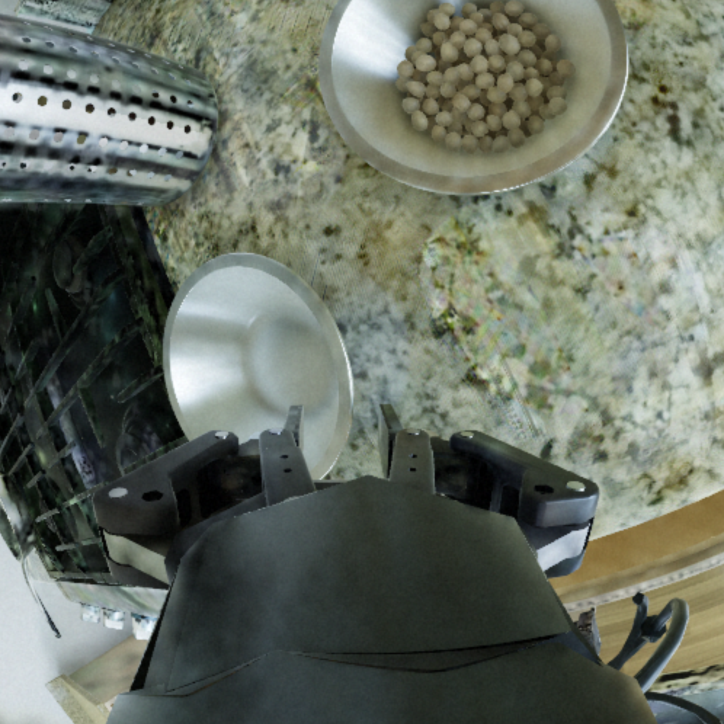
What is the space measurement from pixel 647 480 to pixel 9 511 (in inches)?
32.54

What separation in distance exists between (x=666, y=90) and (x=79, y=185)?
330 mm

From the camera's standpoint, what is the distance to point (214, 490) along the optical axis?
0.442ft

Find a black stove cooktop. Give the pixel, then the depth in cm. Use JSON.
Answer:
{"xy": [146, 288], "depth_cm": 30.0}

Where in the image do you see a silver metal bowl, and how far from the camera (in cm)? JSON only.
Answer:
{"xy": [383, 38], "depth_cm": 17.8}

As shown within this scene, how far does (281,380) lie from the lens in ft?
0.913

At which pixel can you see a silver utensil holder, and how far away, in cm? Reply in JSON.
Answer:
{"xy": [115, 74], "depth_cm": 17.9}

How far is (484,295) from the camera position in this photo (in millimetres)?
211

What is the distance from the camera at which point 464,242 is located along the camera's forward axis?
210mm

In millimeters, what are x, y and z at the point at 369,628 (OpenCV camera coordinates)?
(1, 24, 33)

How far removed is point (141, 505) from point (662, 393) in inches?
8.70

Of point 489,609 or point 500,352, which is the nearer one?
point 489,609

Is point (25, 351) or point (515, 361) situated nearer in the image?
point (515, 361)

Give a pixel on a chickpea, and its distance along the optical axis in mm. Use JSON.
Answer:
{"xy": [506, 64], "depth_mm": 162}

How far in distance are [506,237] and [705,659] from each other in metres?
1.725

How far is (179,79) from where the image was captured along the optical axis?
0.733 ft

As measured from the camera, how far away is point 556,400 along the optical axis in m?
0.204

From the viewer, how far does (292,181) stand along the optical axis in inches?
9.70

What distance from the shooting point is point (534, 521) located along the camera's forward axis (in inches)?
3.88

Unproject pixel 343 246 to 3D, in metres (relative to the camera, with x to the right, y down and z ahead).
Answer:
(-0.010, -0.066, 0.240)

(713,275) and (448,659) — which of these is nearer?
(448,659)
